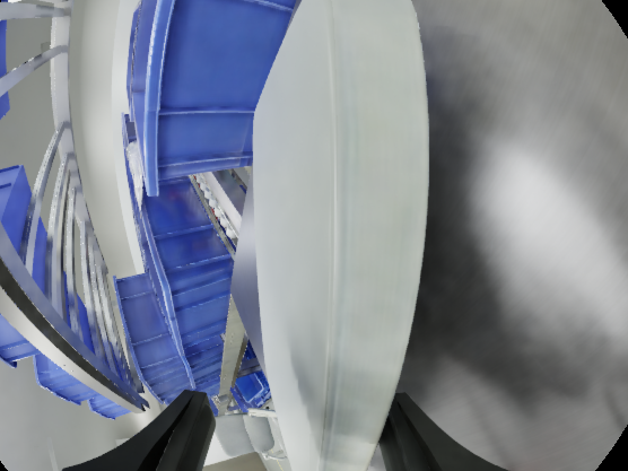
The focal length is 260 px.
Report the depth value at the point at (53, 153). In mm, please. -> 643 millimeters
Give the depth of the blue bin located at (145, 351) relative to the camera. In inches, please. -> 28 inches
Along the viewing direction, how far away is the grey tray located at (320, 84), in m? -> 0.06 meters
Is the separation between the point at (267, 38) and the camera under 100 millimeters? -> no
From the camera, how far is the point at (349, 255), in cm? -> 6 centimeters
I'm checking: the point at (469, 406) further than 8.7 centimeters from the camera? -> yes
